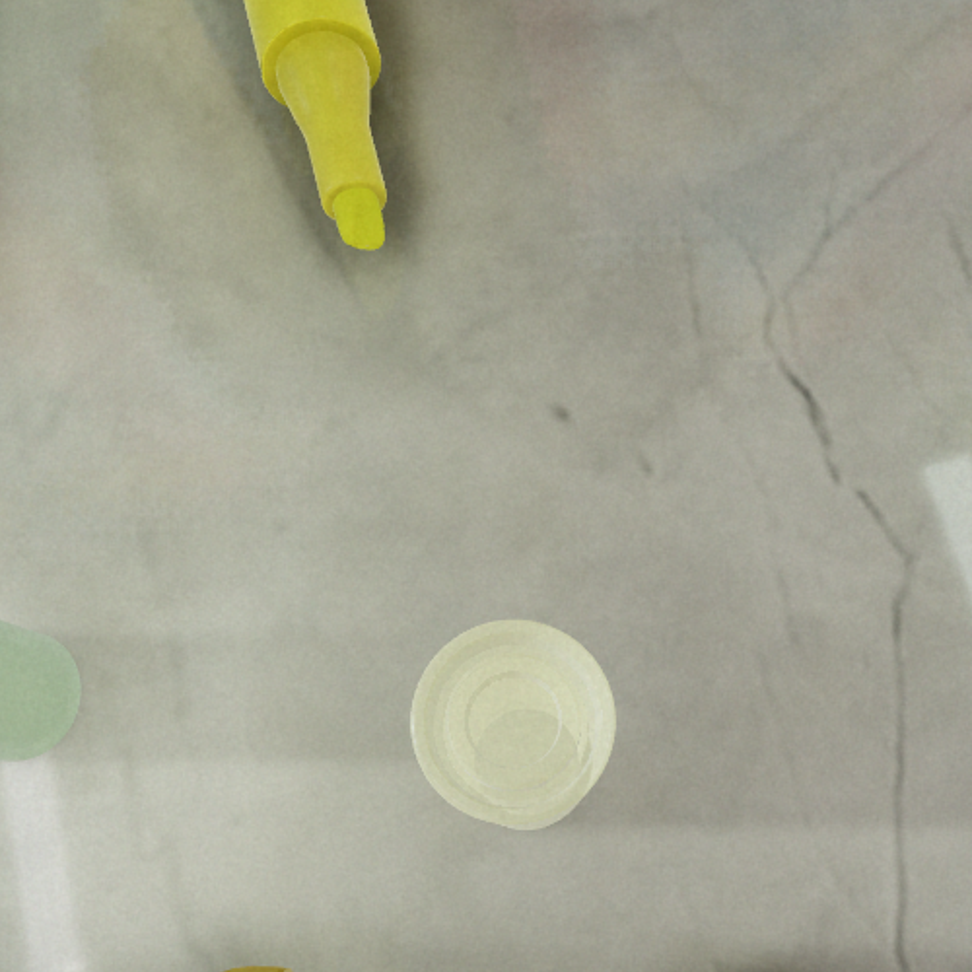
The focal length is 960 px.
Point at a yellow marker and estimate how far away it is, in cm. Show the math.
Location: (335, 32)
Edges: (260, 67), (374, 39)
Size in pixels = √((374 − 260)² + (67 − 39)²) = 117 px
True size ≈ 1.4 cm
Distance = focal length × true size / size in pixels = 960 × 1.4 / 117 = 11.5 cm
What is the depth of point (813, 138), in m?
0.127
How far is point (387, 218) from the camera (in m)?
0.124
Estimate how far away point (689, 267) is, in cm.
12.3
